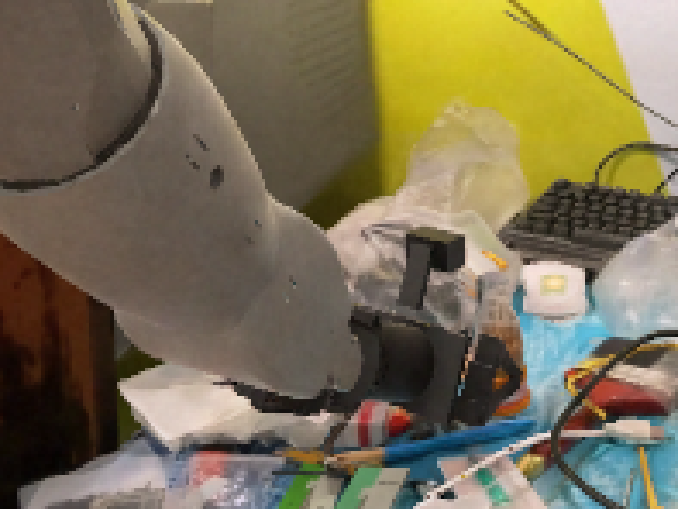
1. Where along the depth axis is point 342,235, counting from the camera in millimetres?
1063
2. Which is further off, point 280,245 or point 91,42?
point 280,245
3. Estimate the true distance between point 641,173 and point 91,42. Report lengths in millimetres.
1081
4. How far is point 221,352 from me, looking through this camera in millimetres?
552
